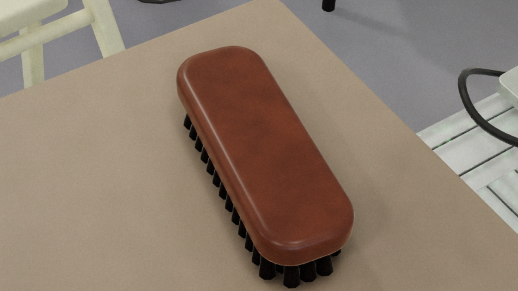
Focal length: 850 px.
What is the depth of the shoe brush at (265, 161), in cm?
46.2
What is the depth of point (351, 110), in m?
0.497
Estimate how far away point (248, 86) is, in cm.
44.8
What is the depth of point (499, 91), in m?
0.687
